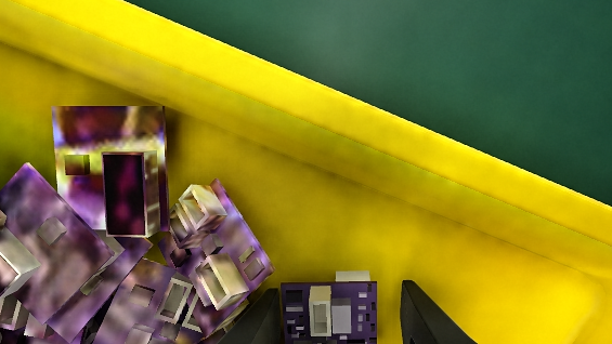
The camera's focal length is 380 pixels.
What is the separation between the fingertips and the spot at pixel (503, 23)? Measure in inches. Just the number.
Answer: 3.4
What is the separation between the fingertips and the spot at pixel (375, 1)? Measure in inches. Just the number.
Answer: 3.2
